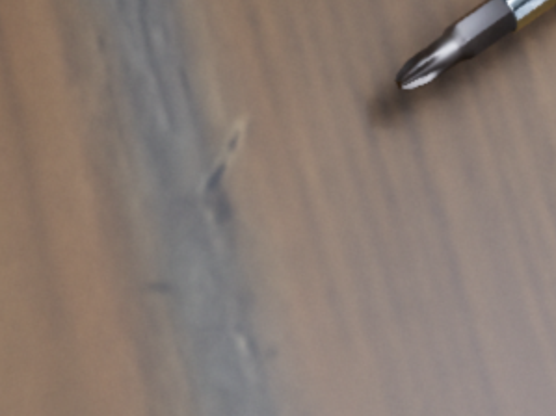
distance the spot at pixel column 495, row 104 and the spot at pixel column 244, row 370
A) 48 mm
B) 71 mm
B)

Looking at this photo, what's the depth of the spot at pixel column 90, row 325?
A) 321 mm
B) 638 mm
B)

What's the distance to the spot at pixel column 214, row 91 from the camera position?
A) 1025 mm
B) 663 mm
B)

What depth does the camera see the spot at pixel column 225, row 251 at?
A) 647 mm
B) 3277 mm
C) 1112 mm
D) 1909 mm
A)

